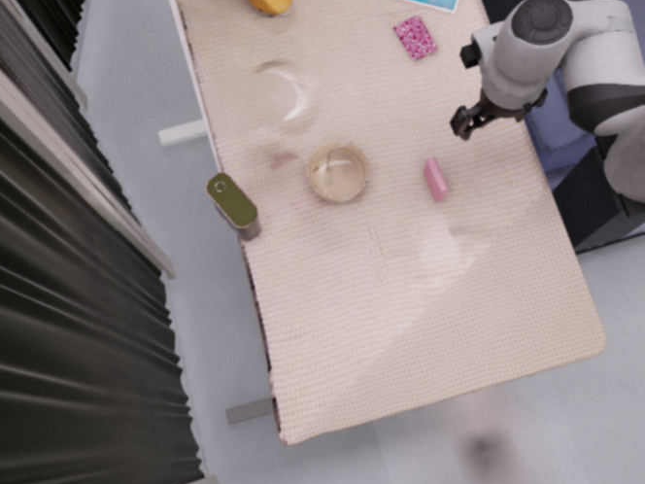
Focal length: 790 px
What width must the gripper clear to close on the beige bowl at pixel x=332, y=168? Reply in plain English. The width across the beige bowl at pixel x=332, y=168 works out to 0.12 metres.
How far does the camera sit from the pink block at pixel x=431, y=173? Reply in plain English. The pink block at pixel x=431, y=173 lies at roughly 1.49 metres from the camera.
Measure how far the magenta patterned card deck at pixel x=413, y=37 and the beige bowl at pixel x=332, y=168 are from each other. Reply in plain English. The beige bowl at pixel x=332, y=168 lies at a distance from the magenta patterned card deck at pixel x=413, y=37 of about 0.33 metres.
